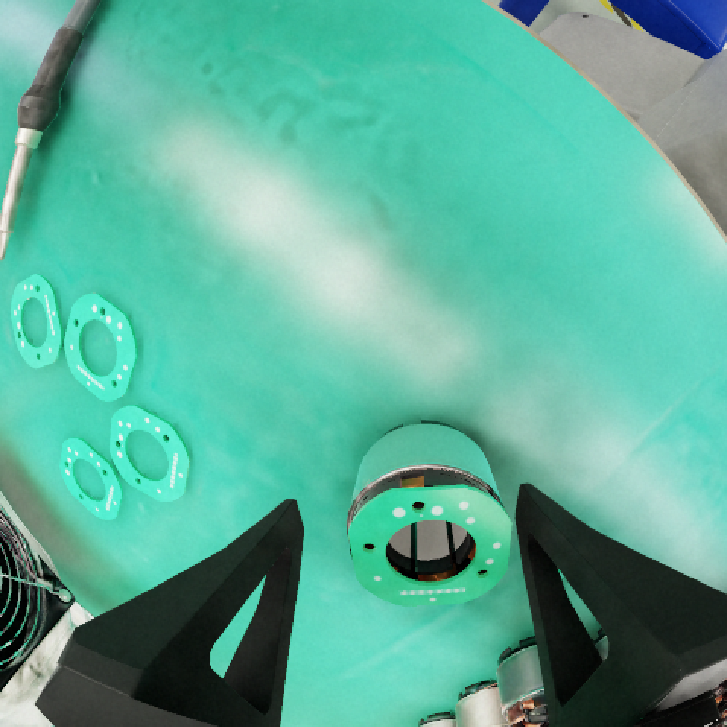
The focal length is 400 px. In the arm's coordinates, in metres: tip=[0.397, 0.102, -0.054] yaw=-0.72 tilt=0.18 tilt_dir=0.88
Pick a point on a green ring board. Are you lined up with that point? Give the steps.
Green ring board: at (73, 450)
Going straight down, the gripper lands at: (408, 468)
Gap right in the picture ≈ -0.155 m
Gap up in the picture ≈ 0.004 m
Picture right, in the arm's axes = (cos(yaw), sin(yaw)) = (cos(-0.72), sin(-0.72)) = (0.752, -0.659)
Picture up, in the arm's axes = (-sin(yaw), cos(yaw)) = (0.659, 0.752)
Move = gap right · picture right + gap up · picture up = -0.155 · (0.752, -0.659) + 0.004 · (0.659, 0.752) = (-0.114, 0.105) m
New position = tip + move = (0.397, 0.102) + (-0.114, 0.105) = (0.283, 0.207) m
Length of the move = √((-0.114)² + 0.105²) = 0.155 m
Lined up (within 0.02 m)? 0.155 ≥ 0.02, so no
